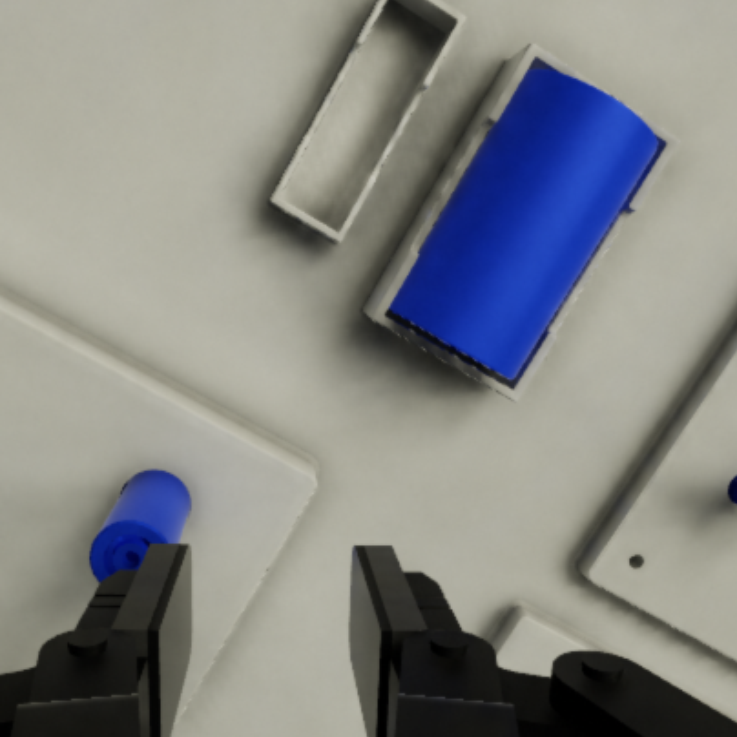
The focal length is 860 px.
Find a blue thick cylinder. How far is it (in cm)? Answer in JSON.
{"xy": [455, 292], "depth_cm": 17.7}
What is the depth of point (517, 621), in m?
0.22
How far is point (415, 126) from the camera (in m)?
0.20
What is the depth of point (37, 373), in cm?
19.4
